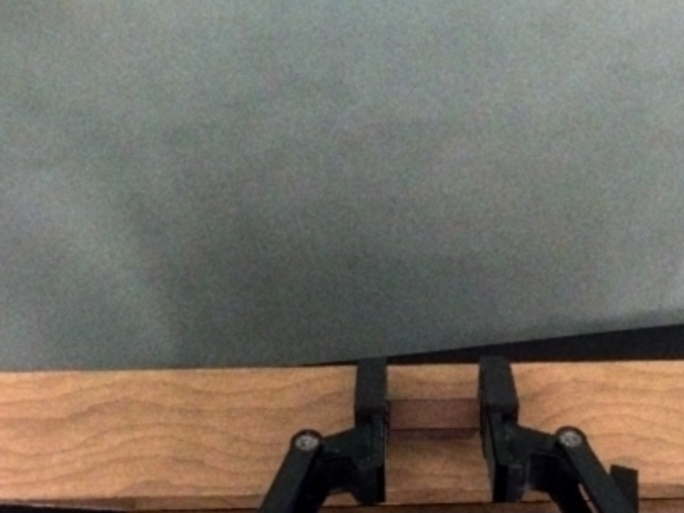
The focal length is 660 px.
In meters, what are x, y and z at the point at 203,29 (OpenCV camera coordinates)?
(-0.055, -0.092, 0.269)

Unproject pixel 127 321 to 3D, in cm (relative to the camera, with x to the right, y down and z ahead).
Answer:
(-11.9, 3.5, 39.4)

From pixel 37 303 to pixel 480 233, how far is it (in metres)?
0.24

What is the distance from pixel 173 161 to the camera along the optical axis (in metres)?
0.32

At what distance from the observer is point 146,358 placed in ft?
1.38

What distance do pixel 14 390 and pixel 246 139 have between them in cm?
14.8

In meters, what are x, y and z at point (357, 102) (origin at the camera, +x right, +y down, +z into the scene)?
(0.007, -0.070, 0.298)

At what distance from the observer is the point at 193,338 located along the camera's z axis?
1.342 ft

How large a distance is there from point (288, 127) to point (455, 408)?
0.578ft

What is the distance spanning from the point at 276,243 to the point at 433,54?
133mm

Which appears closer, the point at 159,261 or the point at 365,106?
the point at 365,106

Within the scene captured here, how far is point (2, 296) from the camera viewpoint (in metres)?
0.37

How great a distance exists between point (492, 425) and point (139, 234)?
23.9 cm

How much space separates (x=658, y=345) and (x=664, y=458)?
0.25 meters

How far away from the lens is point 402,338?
1.398 feet

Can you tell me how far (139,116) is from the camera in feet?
0.97

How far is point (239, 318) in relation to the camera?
0.40 m

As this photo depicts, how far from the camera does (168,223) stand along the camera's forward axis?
0.34 meters

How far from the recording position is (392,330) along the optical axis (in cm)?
41.9
